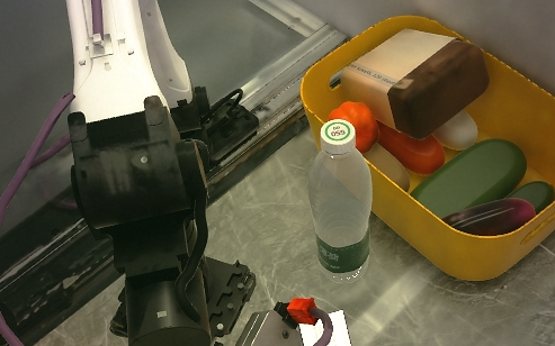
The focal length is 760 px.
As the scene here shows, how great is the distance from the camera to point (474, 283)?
32.95 inches

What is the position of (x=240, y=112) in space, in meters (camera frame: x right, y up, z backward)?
(-0.049, 0.079, -1.001)

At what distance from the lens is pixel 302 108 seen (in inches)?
40.24

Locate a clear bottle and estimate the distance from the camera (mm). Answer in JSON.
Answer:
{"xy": [343, 236], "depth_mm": 764}

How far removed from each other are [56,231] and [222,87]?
0.977 feet

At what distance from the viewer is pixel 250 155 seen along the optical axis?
1009 mm

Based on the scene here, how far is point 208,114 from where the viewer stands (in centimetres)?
87.7

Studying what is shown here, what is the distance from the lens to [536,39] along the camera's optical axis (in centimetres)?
81.8

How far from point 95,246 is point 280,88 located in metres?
0.331

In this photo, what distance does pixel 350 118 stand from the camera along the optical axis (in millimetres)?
884

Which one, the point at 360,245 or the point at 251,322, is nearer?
the point at 251,322

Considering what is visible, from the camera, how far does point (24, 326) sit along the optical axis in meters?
0.864

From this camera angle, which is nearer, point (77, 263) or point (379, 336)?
point (379, 336)

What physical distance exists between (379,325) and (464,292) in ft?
0.329

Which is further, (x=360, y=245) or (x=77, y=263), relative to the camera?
(x=77, y=263)

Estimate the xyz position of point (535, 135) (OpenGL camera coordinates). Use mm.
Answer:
(298, 44, -880)

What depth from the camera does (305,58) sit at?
107.6cm

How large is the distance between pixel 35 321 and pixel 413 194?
454 mm
